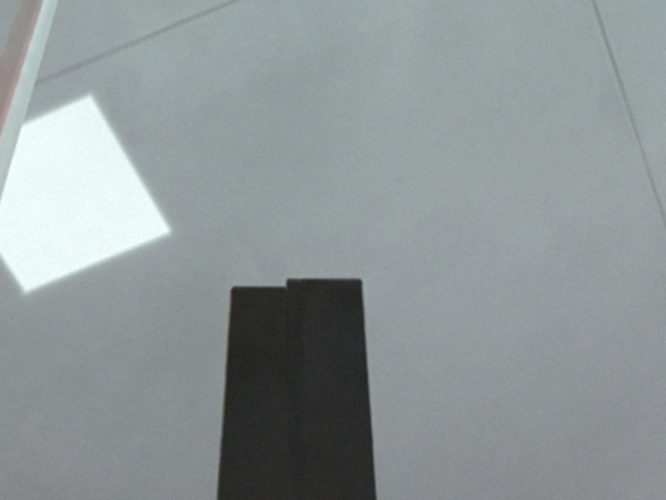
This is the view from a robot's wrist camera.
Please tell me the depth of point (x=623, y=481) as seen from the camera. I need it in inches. ~58.6 inches
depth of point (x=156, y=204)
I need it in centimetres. ~125.1 centimetres
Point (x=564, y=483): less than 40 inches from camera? no
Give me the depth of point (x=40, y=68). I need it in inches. ~45.9 inches
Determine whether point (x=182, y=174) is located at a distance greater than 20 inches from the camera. yes
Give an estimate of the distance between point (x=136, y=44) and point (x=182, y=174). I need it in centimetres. ~13.9 centimetres
